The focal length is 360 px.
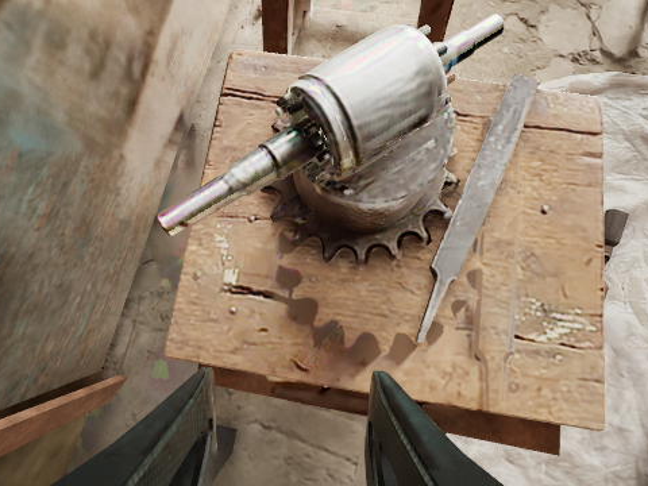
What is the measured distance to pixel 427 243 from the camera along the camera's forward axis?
0.855 feet

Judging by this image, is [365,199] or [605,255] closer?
[365,199]

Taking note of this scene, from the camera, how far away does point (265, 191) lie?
27.1 cm

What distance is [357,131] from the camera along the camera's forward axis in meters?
0.158

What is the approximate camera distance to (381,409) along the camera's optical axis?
3.09 inches

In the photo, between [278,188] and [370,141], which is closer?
[370,141]

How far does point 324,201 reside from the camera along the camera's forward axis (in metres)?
0.220

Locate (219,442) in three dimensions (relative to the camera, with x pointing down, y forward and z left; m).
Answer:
(0.332, 0.591, 0.175)

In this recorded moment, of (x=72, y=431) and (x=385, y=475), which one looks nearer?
(x=385, y=475)

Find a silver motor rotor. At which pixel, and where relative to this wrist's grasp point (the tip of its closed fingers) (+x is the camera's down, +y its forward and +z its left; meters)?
(370, 100), offset (-0.101, 0.061, -0.029)

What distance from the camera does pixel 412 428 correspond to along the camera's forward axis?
6.9 cm

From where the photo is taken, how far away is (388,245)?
0.257 meters

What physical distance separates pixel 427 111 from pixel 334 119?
1.89 inches

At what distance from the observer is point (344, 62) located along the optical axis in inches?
6.27

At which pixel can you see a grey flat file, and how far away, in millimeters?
(504, 138), 282 millimeters

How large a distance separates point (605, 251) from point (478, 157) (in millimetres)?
595

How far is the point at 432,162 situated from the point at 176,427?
7.25 inches

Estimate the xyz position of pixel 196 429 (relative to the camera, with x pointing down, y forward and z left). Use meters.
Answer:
(0.040, 0.075, 0.027)

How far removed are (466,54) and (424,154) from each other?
0.174 feet
